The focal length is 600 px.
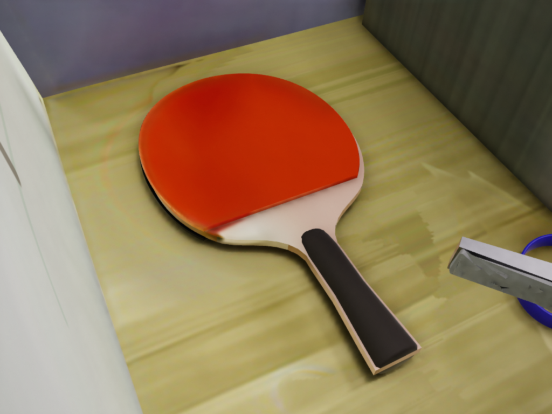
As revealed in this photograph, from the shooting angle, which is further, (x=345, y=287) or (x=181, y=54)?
(x=181, y=54)

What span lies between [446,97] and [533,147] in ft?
0.298

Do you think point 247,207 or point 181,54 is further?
point 181,54

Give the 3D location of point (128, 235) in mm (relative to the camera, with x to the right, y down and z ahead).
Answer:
(-95, 18, 390)

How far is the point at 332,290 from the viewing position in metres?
0.355

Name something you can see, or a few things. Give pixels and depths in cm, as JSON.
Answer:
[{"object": "red ping pong paddle", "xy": [274, 190], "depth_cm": 40.0}]

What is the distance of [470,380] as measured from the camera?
0.340 metres

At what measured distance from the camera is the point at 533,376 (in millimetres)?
343

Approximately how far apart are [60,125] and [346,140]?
0.698 feet

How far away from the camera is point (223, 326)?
1.157 feet

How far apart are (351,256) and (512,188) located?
0.137 meters

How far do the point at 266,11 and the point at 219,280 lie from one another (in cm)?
25.0

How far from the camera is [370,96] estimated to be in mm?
491

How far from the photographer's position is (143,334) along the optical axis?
34.7cm

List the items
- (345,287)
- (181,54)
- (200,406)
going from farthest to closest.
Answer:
(181,54) → (345,287) → (200,406)

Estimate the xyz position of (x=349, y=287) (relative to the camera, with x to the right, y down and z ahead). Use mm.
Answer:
(42, 46, 348)

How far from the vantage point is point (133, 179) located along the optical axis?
1.381ft

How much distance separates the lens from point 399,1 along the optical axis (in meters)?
0.494
